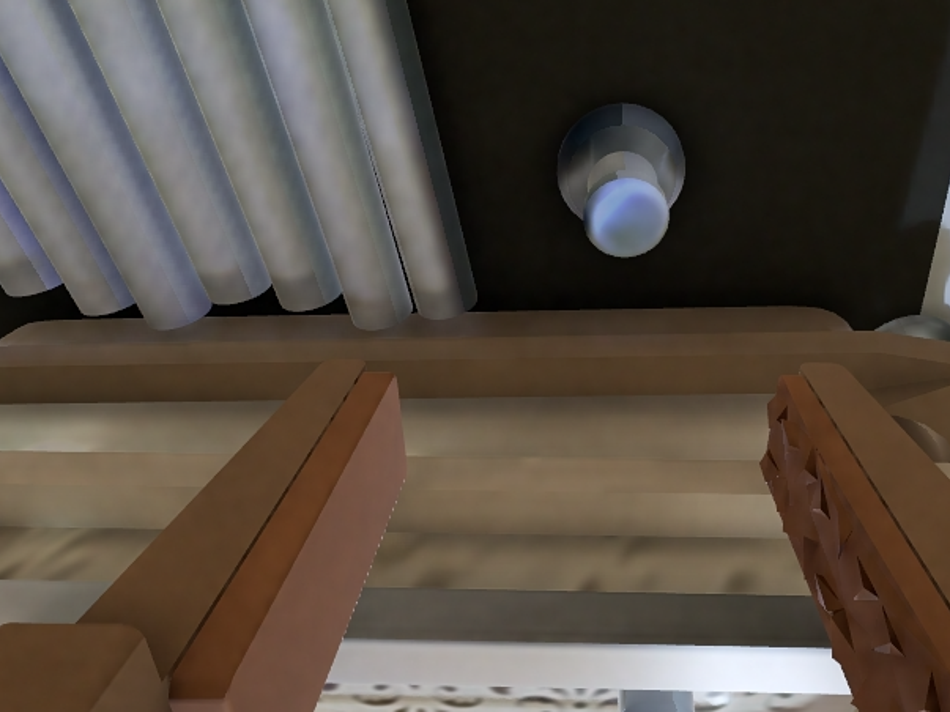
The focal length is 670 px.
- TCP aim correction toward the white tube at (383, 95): 4.5 centimetres to the left, 2.2 centimetres up.
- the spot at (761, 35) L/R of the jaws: Right.
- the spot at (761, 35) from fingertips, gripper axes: 4.3 centimetres to the right, 3.4 centimetres up, 11.8 centimetres forward.
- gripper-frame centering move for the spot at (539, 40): 1.1 centimetres to the left, 3.3 centimetres up.
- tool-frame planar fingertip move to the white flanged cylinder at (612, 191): 0.7 centimetres to the right, 0.3 centimetres up.
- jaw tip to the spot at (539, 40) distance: 12.4 centimetres.
